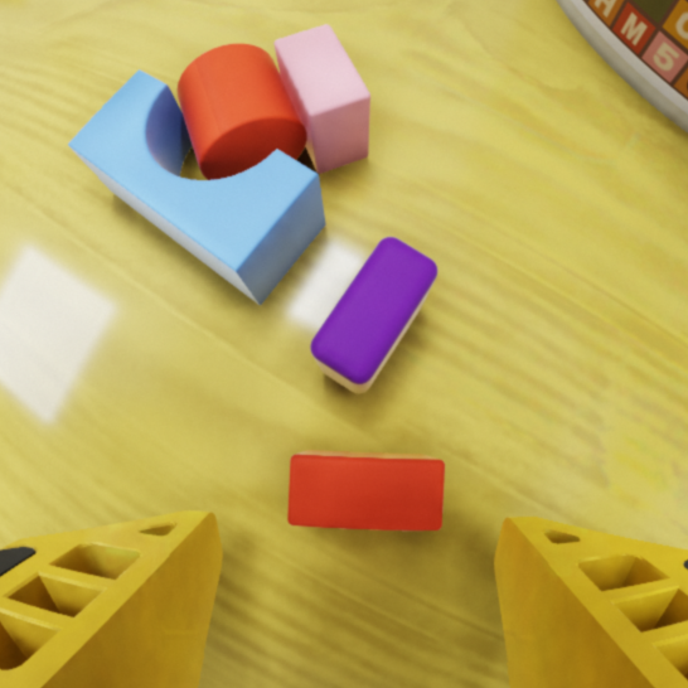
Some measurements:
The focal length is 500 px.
**Question:** Which is the more faraway one, the small pink block located at [321, 58] or the small red block located at [364, 503]?
**Answer:** the small pink block

**Question:** wondering how long the small red block located at [364, 503] is
**Answer:** 1.1 inches

**Question:** Compared to 1 inch, is the small purple block located at [369, 304] wider? Write 1 for yes and 0 for no.
**Answer:** 0

**Question:** If I drew a straight line from the blue arch block located at [266, 224] to the small red block located at [364, 503], how long would it be?
**Answer:** 2.3 inches

